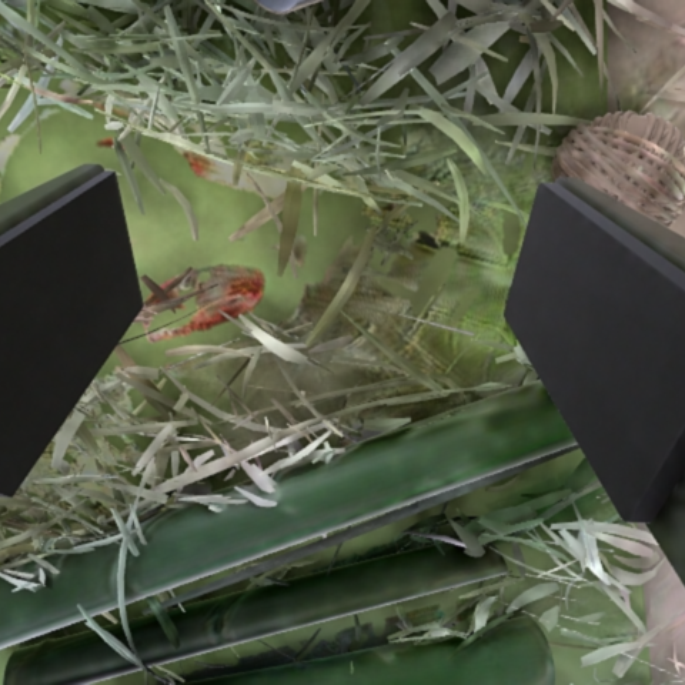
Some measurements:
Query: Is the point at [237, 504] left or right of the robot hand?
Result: Left
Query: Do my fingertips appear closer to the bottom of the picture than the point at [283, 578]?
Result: No
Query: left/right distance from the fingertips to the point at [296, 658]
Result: Left 1.6 cm
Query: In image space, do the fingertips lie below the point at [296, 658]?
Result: No
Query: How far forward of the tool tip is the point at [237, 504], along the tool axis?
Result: 3.9 cm
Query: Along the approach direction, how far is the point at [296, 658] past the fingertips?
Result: 3.6 cm
